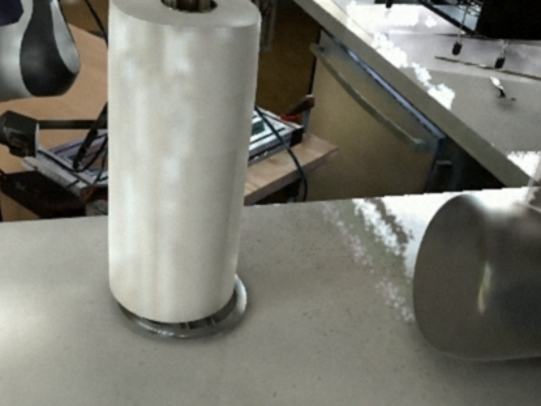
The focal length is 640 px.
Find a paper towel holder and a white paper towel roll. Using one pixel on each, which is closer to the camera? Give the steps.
Paper towel holder: pixel (189, 333), depth ≈ 60.4 cm
White paper towel roll: pixel (190, 111), depth ≈ 46.7 cm
Depths: 46.7 < 60.4
Closer: white paper towel roll
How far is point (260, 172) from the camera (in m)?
1.242
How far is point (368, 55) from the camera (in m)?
1.383
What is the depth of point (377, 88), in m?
1.363
